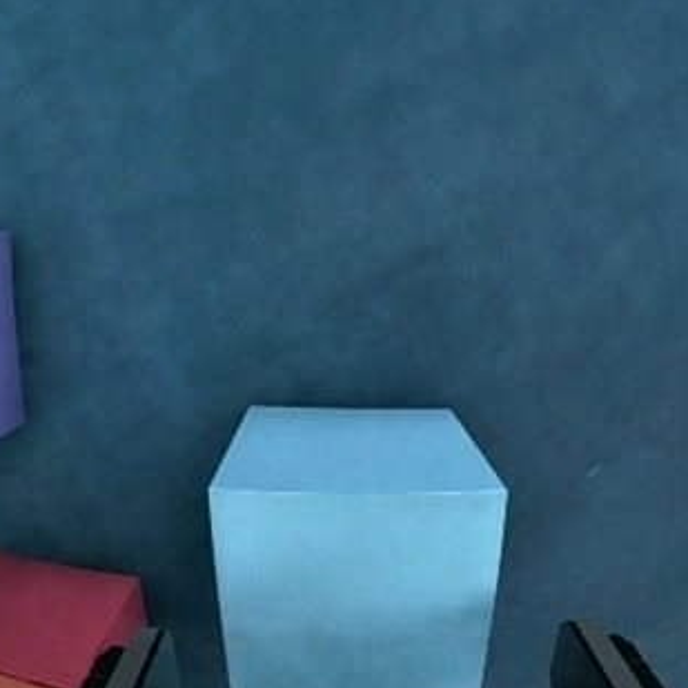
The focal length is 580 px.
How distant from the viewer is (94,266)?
19.0 centimetres

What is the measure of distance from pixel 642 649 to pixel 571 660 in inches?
6.61

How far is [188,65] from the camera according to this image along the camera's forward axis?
0.177m

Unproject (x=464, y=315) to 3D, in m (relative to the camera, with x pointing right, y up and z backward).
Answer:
(0.041, 0.009, -0.194)

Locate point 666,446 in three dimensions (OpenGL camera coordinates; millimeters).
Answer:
(127, -45, -206)

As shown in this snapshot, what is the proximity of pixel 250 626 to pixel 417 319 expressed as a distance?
0.110 meters

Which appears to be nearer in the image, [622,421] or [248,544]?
[248,544]

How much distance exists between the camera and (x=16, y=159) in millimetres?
182

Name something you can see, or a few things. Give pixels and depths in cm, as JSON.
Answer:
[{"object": "pink cube", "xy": [72, 613], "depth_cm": 18.3}, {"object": "light blue cube", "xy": [321, 582], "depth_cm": 13.8}]

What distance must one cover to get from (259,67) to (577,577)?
231 mm

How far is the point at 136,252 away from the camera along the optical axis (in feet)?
0.620

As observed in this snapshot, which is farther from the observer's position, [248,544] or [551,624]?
[551,624]

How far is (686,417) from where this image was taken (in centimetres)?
20.4

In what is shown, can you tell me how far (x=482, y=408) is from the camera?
0.658 ft

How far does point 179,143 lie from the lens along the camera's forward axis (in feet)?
0.597

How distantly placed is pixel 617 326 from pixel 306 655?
150mm

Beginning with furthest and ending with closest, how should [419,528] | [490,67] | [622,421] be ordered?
[622,421] > [490,67] > [419,528]

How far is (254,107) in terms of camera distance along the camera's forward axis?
180 mm
